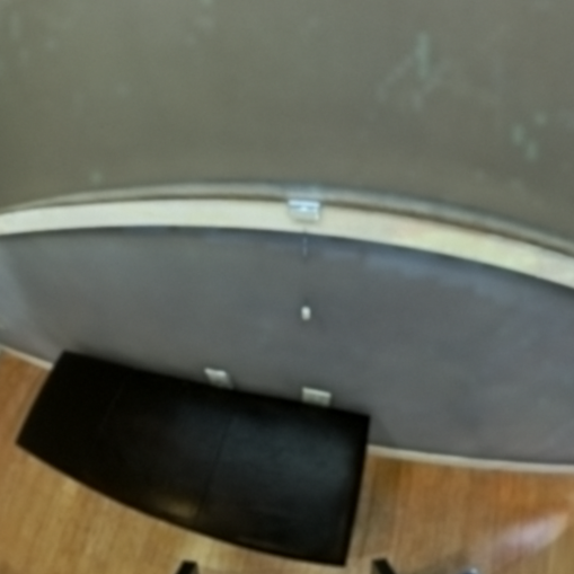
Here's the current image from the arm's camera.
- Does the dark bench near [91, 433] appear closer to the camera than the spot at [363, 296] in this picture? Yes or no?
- No.
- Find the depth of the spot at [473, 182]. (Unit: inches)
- Approx. 14.5 in.
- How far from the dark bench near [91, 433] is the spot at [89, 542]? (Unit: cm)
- Approx. 63.1 cm.
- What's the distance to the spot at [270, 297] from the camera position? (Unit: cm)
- Approx. 65.5 cm.
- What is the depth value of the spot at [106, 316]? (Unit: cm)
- Approx. 88.1 cm.
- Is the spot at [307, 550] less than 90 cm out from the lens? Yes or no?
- Yes.
